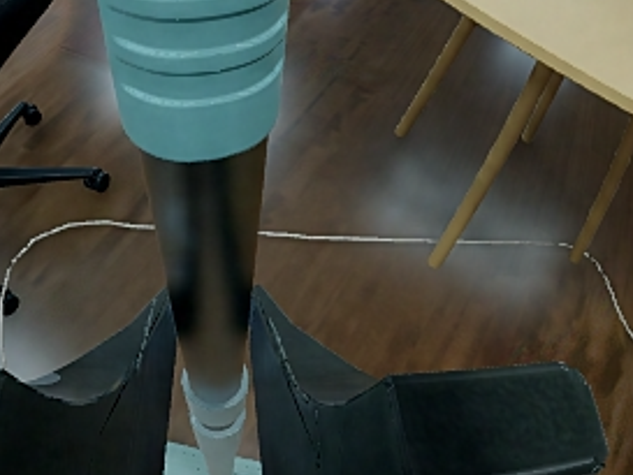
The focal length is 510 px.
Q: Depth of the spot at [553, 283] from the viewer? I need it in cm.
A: I'd estimate 123.5 centimetres.
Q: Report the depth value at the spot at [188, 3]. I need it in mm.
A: Estimated at 48 millimetres.
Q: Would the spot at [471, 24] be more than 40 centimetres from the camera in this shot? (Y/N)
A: Y.
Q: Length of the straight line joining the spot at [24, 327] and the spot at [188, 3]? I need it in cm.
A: They're about 117.8 centimetres apart.
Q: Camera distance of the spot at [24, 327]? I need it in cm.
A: 101.0 centimetres.
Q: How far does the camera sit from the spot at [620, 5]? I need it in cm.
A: That's 61.4 centimetres.
